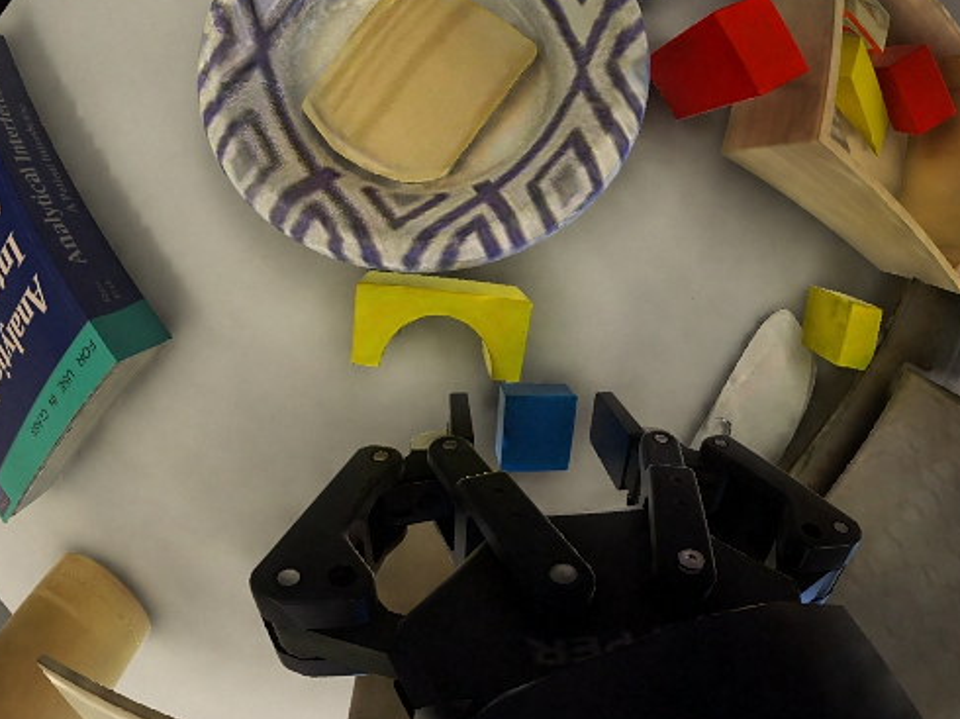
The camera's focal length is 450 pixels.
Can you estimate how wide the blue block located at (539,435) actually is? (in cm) Roughly 3.0 cm.
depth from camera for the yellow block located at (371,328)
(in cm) The yellow block located at (371,328) sits about 14.7 cm away.
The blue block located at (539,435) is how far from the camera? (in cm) It's about 17.0 cm away.
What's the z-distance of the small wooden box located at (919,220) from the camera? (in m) Close to 0.127 m.
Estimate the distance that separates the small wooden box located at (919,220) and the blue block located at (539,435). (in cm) I'd say 23.7 cm.
